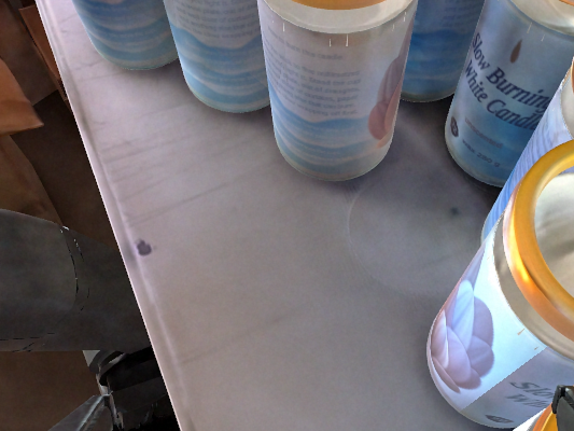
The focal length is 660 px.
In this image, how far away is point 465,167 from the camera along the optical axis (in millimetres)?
357

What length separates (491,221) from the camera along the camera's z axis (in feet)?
1.048

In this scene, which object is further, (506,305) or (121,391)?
(121,391)

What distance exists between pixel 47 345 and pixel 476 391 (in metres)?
0.395

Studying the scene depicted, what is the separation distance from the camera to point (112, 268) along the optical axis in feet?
1.864

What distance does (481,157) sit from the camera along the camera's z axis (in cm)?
34.1

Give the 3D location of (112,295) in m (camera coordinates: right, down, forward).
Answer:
(-0.145, 0.067, 0.553)

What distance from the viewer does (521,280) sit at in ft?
0.613

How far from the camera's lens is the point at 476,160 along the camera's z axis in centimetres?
34.5

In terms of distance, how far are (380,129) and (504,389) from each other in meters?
0.139

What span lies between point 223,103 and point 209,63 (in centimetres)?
3.5

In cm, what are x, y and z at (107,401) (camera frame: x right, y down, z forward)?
(-3.4, 3.5, 12.6)

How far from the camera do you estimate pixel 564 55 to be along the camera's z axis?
0.855 feet

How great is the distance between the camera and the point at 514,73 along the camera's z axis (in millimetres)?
282

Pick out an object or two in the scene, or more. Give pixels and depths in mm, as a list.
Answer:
- candle jar (361,78): 277 mm

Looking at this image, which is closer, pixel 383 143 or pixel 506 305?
pixel 506 305

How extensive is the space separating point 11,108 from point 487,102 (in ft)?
2.610

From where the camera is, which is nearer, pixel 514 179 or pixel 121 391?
pixel 514 179
